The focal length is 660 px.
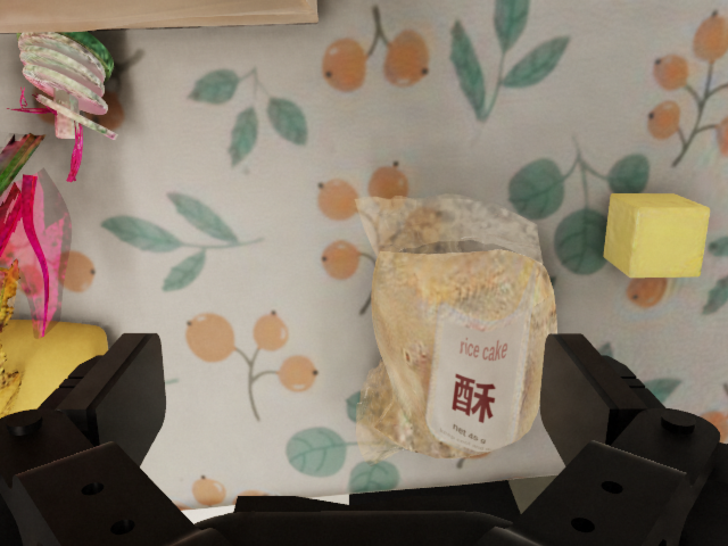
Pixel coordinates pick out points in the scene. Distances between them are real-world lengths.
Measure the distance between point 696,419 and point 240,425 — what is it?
29.4 cm

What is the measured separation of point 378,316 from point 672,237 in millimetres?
142

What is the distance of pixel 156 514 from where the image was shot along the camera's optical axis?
0.07 meters

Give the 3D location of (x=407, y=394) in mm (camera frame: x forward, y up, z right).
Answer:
(324, -60, 22)

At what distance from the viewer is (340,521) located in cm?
8.1

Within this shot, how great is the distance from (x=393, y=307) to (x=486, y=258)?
0.161ft

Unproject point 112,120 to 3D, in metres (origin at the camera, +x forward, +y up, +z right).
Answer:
(0.314, 0.073, -0.121)

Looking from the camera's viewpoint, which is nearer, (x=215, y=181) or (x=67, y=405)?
(x=67, y=405)

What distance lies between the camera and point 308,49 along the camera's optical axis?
30.7 centimetres

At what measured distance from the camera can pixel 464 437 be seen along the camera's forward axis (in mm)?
310

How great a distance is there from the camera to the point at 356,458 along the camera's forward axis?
0.37m

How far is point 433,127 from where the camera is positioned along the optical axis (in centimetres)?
31.9

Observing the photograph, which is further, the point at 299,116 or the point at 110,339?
the point at 110,339

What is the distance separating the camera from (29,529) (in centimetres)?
8.0

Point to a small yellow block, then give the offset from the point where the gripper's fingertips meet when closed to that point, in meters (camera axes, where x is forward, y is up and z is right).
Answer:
(668, 231), offset (0.148, 0.040, 0.142)

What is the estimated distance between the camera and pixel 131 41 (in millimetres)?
303
